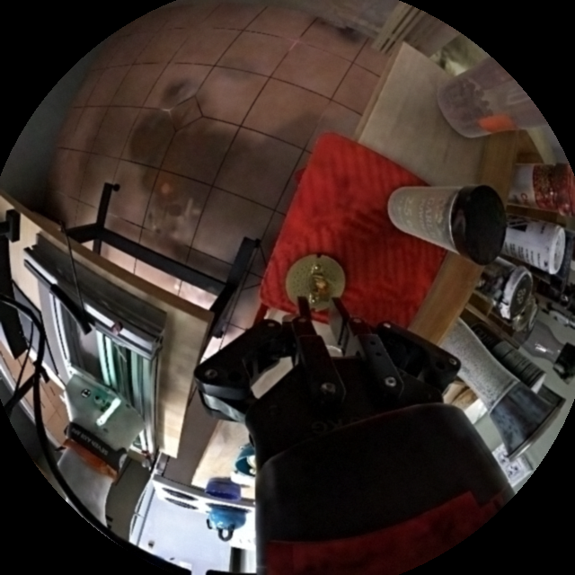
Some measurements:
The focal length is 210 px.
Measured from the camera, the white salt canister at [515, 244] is 5 in away.
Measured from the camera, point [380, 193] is 7 in away.
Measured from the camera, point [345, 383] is 3 in away.
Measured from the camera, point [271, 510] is 1 in away.
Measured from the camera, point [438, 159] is 6 in away.
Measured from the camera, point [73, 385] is 10 in away.
